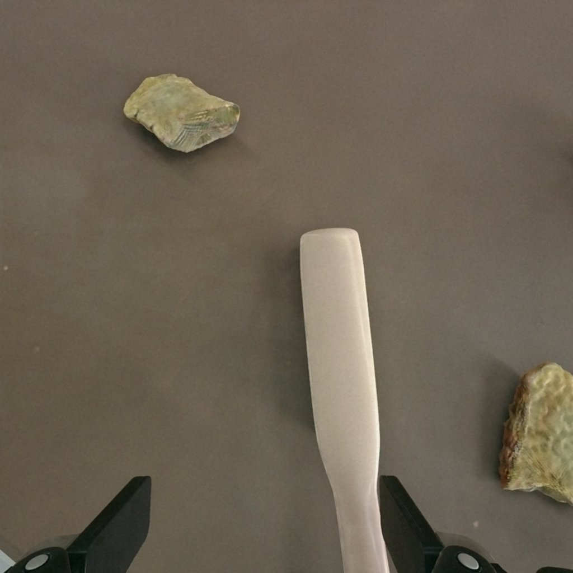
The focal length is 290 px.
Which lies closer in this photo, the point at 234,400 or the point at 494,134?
the point at 234,400

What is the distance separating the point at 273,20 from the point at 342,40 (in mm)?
63

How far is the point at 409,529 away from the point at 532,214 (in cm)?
25.7

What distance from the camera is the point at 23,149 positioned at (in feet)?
0.787

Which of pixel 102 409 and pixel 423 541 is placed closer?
pixel 423 541

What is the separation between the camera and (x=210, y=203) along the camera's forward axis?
23.5 centimetres

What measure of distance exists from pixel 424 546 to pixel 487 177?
26.0 cm

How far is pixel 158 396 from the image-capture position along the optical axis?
21.6cm

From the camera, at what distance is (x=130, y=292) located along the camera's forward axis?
0.740 feet

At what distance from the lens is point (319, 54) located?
252 millimetres

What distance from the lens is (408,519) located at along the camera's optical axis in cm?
8.5

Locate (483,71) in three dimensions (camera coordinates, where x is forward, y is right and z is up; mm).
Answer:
(251, 169, 185)

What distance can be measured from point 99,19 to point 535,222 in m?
0.407

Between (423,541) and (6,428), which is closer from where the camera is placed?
(423,541)

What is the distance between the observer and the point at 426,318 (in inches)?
8.83

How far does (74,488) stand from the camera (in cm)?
20.8

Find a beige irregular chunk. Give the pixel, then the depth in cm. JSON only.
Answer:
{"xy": [205, 123], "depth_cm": 21.5}

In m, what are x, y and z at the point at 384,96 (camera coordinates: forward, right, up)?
(0.247, 0.083, 0.161)
